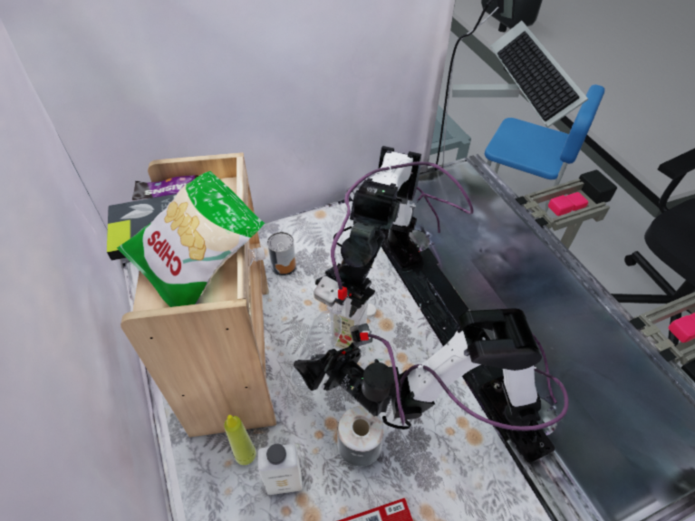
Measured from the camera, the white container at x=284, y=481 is 100.6 cm away.
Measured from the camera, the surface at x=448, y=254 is 151.8 cm away.
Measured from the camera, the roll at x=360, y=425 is 109.2 cm away.
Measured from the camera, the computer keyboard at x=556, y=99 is 133.1 cm away.
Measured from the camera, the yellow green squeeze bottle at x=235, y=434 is 97.9 cm away.
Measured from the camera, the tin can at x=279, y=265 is 141.0 cm away.
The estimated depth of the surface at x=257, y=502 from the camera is 105.2 cm.
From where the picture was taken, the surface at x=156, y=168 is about 103.0 cm away.
